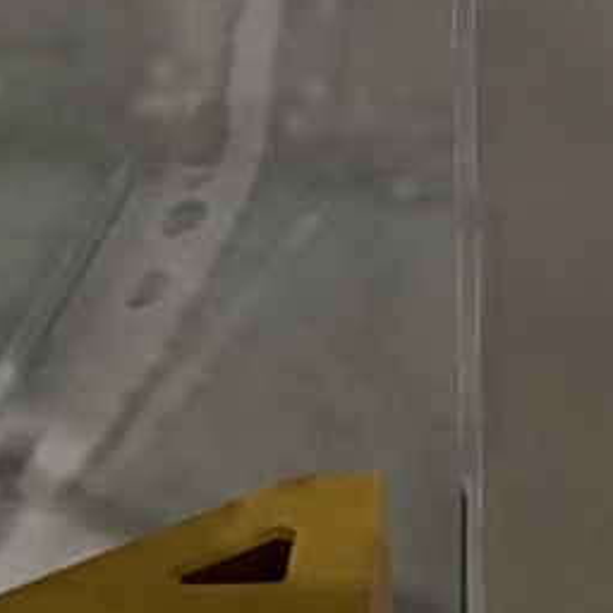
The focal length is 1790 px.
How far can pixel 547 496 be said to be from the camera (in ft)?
0.21

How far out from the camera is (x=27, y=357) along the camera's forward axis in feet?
0.95

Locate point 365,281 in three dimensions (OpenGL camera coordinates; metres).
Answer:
(0.011, 0.005, -0.336)

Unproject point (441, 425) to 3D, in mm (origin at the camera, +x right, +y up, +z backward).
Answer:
(22, -19, -287)

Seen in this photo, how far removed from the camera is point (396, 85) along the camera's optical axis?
1.252 ft

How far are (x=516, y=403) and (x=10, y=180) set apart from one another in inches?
12.32

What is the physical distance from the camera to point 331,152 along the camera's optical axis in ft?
1.25

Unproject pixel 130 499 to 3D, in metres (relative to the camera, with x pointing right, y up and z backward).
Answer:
(-0.025, -0.027, -0.259)

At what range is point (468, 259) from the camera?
0.24 m

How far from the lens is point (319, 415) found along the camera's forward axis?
0.29 m

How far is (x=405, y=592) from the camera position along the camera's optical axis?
24.3 cm

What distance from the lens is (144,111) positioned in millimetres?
385

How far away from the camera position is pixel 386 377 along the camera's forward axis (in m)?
0.30
